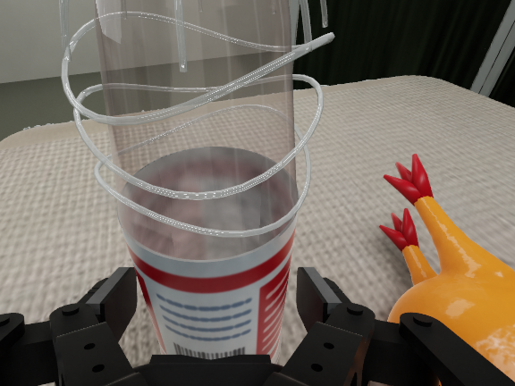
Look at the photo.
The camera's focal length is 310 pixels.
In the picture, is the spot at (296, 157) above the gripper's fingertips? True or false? True.
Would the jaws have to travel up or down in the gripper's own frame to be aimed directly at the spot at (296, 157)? Up.
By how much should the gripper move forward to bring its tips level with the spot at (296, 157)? 8.4 in.
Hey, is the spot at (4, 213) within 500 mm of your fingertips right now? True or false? True.
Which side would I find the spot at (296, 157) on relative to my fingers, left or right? Right.
